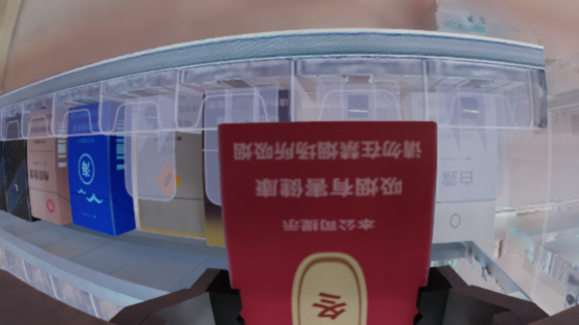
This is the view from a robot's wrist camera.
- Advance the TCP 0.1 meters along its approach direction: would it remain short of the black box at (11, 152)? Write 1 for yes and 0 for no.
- 0
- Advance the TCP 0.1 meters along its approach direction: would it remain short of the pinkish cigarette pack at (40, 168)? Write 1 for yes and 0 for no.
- 0
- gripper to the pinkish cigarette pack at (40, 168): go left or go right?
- left
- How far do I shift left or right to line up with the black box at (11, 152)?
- 29.2 centimeters left
